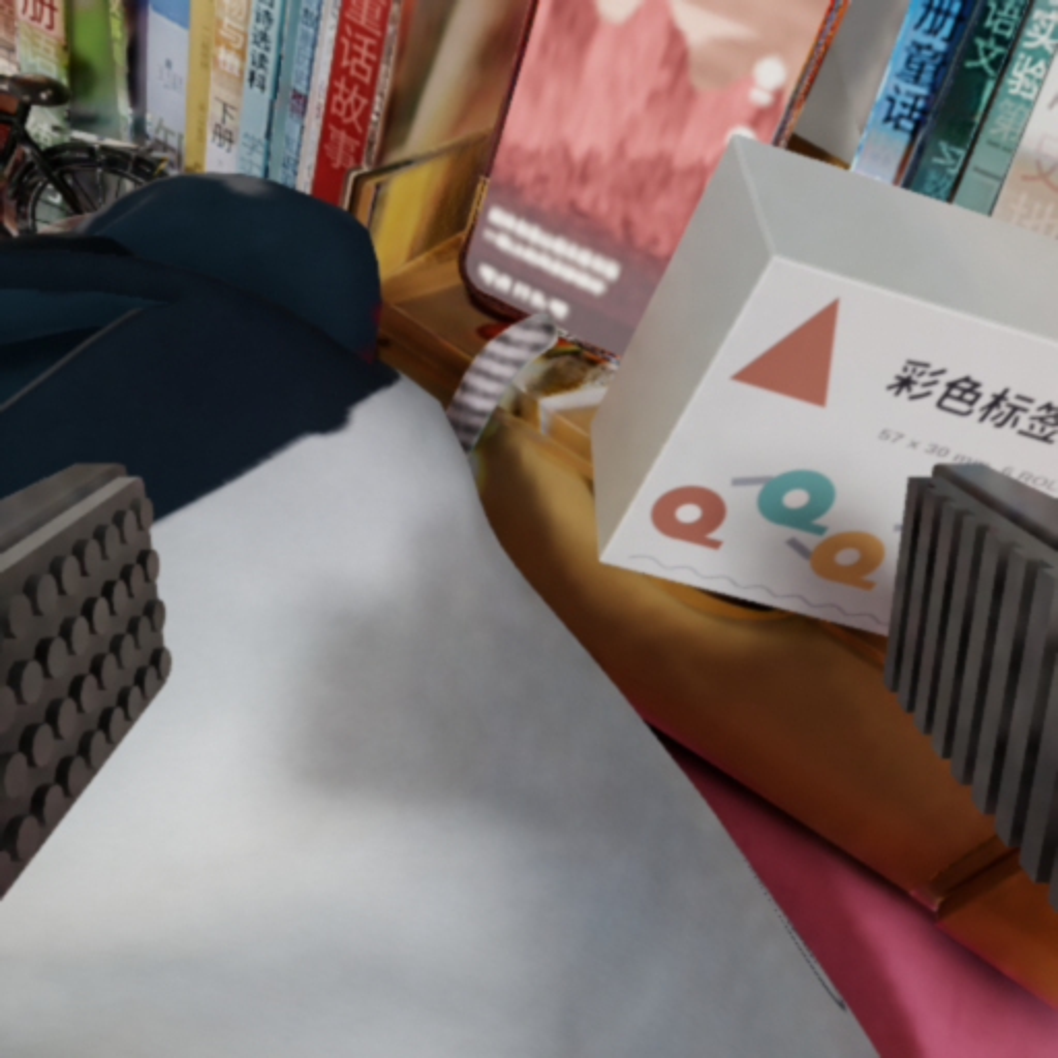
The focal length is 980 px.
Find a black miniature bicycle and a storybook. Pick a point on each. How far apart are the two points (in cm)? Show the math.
Black miniature bicycle: at (96, 162), depth ≈ 33.5 cm
Storybook: at (269, 102), depth ≈ 30.7 cm
Offset in the image plane ≈ 6.8 cm
Depth offset = 33.5 - 30.7 = 2.8 cm
Straight-line distance = √(offset in the image plane² + depth offset²) = √(6.8² + 2.8²) = 7.4 cm
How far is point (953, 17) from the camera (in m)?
0.241
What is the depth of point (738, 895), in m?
0.195
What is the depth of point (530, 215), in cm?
28.0
